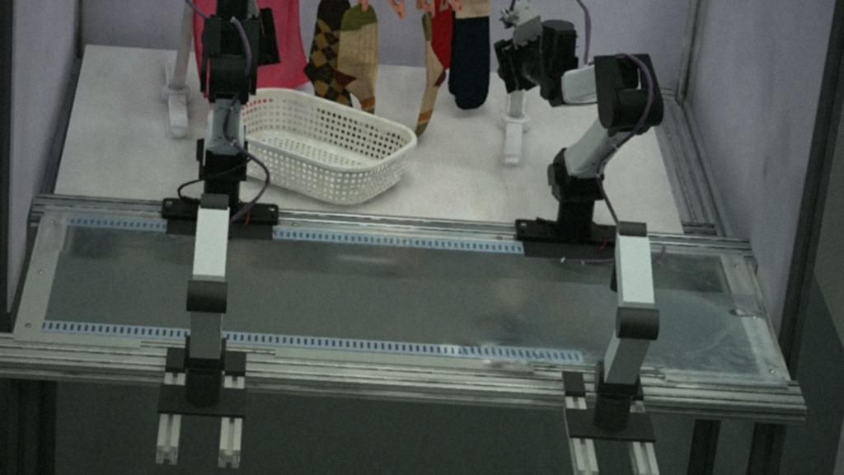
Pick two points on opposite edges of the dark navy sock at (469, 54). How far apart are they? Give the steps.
Physical size ≈ 6.8 cm
Edges: (455, 54), (490, 54)
Apparent size = 490 − 455 = 35 px
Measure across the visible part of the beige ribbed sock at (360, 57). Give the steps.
Physical size ≈ 7.5 cm
Edges: (338, 56), (378, 59)
Apparent size = √((378 − 338)² + (59 − 56)²) = 40 px
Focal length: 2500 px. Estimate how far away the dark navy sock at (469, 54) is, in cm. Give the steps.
Distance from the camera = focal length × physical size / apparent size = 2500 × 6.8 / 35 = 485.7 cm
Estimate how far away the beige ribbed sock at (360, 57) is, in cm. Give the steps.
Distance from the camera = focal length × physical size / apparent size = 2500 × 7.5 / 40 = 468.8 cm
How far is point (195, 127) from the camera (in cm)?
464.4
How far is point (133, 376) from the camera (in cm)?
381.0
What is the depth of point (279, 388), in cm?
381.8
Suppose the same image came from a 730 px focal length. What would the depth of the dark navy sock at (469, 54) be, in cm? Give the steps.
Distance from the camera = focal length × physical size / apparent size = 730 × 6.8 / 35 = 141.8 cm
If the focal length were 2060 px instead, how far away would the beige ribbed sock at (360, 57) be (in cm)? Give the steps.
Distance from the camera = focal length × physical size / apparent size = 2060 × 7.5 / 40 = 386.2 cm
